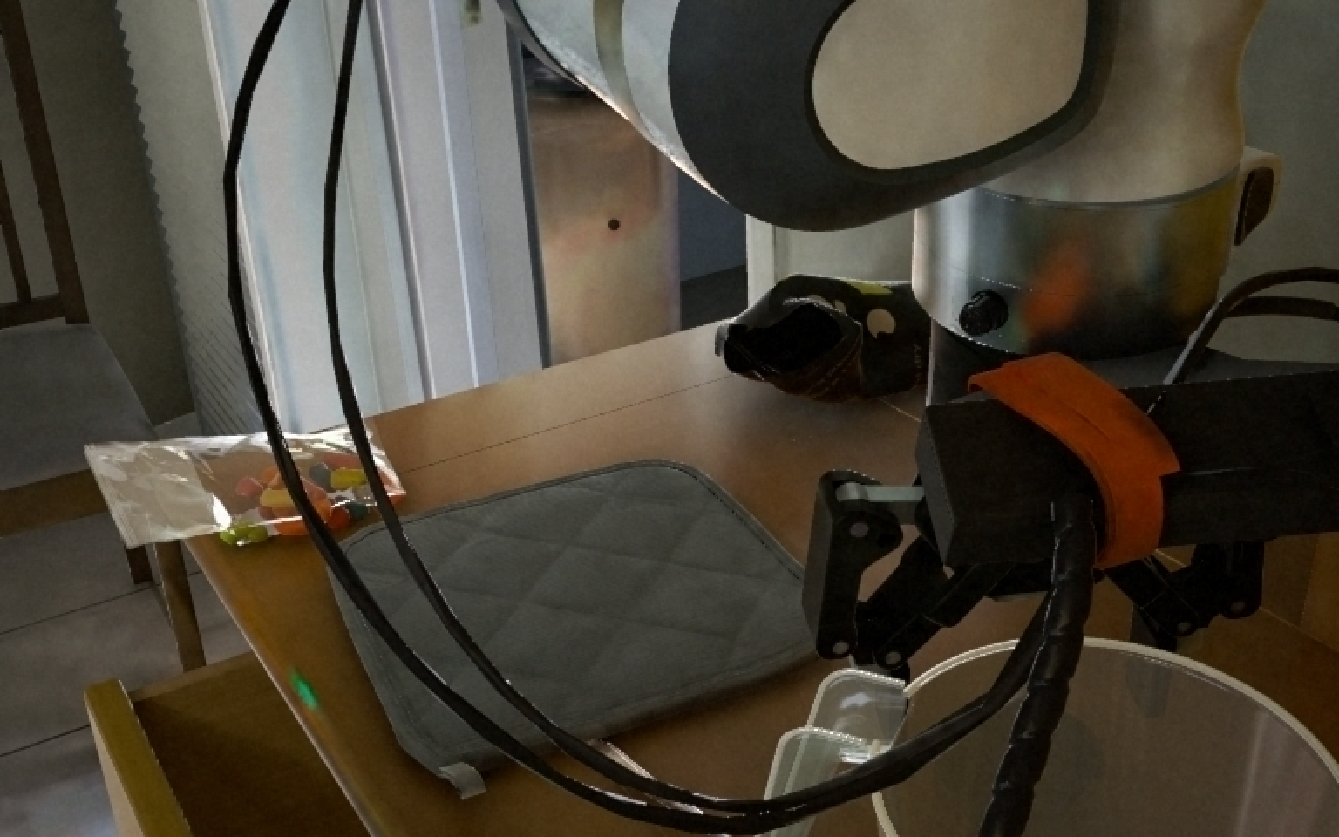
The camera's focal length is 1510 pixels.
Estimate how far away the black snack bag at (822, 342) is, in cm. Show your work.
Physical span ≈ 7.4 cm
Opposite edges: (818, 400), (827, 275)
Span in pixels = √((827 - 818)² + (400 - 275)²) = 125 px
Distance from the camera = focal length · physical span / span in pixels = 1510 · 7.4 / 125 = 89.4 cm
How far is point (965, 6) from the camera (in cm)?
32.5
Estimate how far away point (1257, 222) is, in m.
0.47
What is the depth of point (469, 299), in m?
1.94
